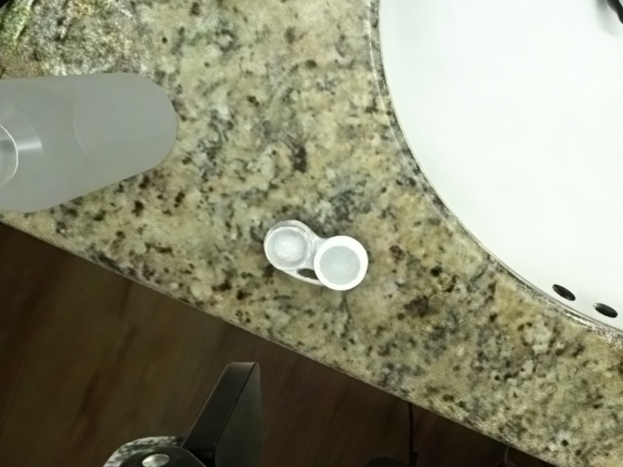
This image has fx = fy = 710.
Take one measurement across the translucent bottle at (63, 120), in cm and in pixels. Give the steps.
Actual size ~ 5.4 cm
Endpoints: (49, 76), (86, 193)
Size in the image = sqrt((86 - 49)**2 + (193 - 76)**2) = 123 px
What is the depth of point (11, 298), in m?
1.361
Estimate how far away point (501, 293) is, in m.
0.431
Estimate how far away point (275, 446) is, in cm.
140.5
